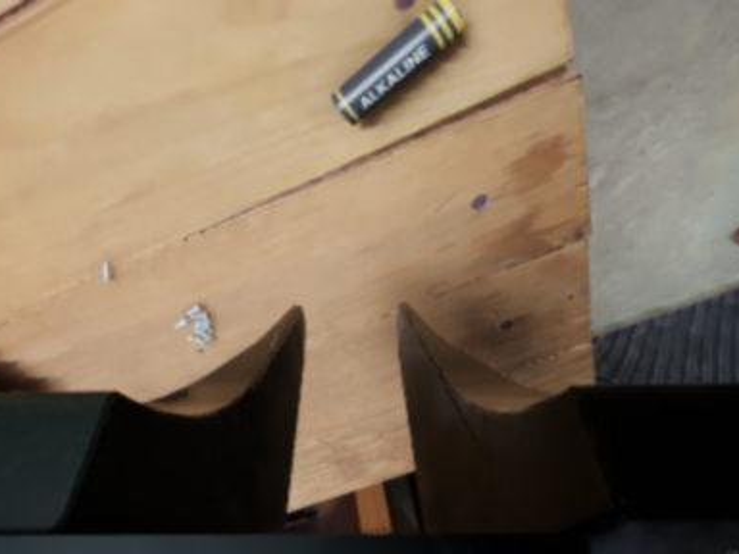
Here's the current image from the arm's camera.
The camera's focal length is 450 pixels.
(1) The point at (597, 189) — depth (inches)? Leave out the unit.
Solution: 31.9
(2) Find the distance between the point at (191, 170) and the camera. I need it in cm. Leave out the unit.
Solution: 17.8
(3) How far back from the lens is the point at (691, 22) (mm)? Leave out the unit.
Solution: 652
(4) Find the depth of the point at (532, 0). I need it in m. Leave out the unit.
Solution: 0.163
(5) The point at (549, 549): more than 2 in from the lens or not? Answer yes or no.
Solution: No
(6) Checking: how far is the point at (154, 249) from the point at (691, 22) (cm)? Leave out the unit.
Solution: 78.3
